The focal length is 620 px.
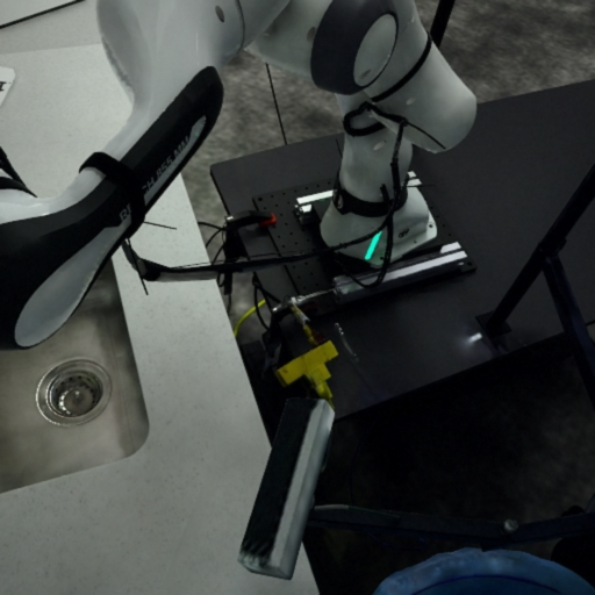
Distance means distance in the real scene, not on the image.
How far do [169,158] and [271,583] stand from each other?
557 millimetres

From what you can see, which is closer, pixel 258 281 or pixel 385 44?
pixel 385 44

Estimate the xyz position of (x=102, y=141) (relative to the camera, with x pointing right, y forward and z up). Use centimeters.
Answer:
(-35.9, 114.0, 28.8)

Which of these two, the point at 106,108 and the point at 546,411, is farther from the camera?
the point at 546,411

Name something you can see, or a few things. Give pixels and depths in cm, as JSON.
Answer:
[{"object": "sink drain strainer", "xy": [76, 404], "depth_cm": 104.5}]

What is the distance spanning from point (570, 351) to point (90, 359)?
1.48 meters

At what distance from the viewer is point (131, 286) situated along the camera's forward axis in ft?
3.19

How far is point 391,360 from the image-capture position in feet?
3.65

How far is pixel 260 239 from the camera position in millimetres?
1233

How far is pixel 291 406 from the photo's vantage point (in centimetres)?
64.8

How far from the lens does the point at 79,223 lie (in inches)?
14.81

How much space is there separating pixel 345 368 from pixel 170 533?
43.5 centimetres

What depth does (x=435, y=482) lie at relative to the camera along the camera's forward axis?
1741 mm

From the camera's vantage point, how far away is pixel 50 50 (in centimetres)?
126.6

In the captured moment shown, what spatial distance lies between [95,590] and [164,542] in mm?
93

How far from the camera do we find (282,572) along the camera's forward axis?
54.4cm

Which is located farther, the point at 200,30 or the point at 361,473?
the point at 361,473

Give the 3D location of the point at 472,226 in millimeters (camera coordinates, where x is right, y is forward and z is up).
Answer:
(373, 1316, 152)
